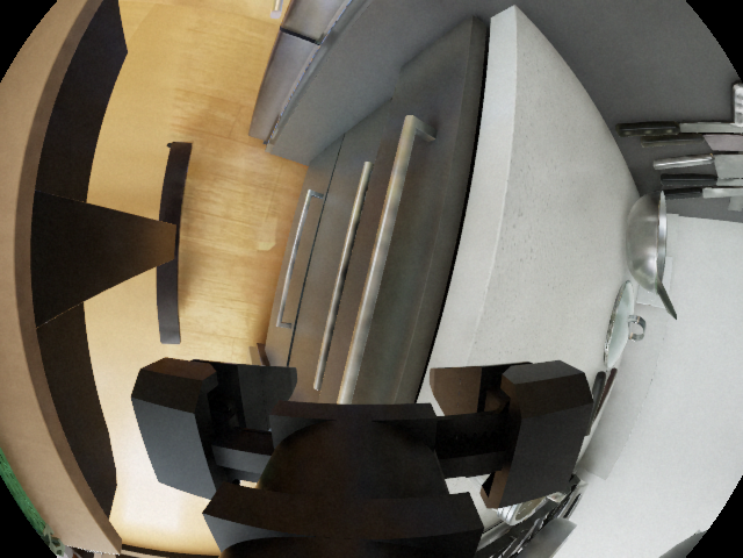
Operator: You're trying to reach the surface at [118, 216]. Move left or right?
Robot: left
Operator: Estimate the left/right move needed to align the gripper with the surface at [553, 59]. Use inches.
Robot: right by 8.4 in
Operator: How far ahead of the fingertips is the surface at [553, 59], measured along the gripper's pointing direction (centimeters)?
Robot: 5.1 cm
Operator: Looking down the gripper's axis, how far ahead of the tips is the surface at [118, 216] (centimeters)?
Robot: 9.9 cm
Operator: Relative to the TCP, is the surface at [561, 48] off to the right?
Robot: yes
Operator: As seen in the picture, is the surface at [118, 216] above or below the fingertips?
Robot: above
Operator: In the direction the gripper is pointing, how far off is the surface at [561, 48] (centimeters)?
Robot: 4.9 cm
